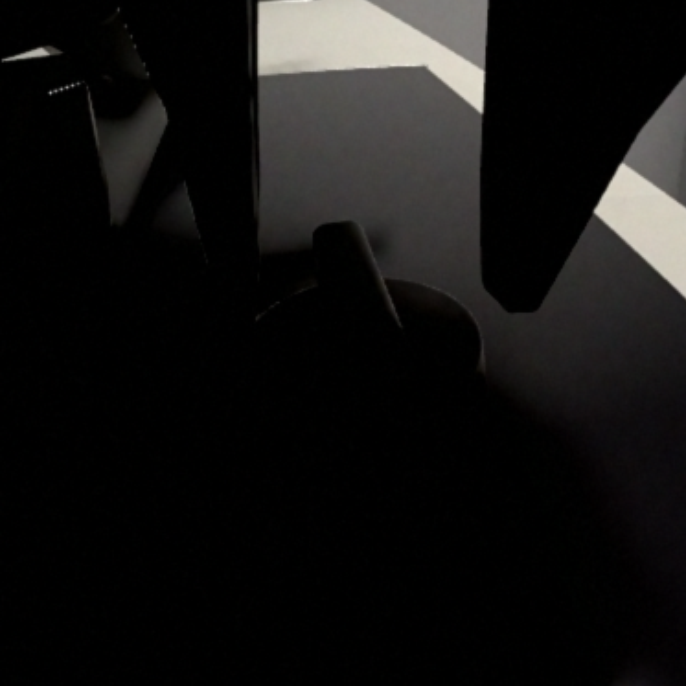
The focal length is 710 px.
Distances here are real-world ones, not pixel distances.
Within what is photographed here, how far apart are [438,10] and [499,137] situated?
5.992 feet

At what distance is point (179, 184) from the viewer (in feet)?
0.78

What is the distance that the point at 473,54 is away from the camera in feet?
5.86

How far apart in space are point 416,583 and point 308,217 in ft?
0.44

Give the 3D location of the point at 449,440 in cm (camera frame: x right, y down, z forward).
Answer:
(1.8, 1.6, 11.7)

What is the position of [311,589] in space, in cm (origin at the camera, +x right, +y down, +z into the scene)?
(-0.5, 3.5, 9.7)

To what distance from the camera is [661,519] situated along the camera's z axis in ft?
0.33

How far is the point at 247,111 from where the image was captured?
0.07 m

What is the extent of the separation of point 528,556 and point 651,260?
12.1 cm

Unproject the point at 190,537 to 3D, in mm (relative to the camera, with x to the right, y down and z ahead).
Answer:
(-25, 30, 107)

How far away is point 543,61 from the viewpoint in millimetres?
100

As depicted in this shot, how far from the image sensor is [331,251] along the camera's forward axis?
0.406 feet

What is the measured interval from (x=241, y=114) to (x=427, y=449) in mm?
64

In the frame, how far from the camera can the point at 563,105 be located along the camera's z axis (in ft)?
0.26

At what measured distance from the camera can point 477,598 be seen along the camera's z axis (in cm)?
9.3

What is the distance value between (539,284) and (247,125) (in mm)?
48

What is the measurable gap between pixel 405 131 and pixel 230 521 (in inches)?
8.18

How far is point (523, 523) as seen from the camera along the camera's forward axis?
0.10 metres
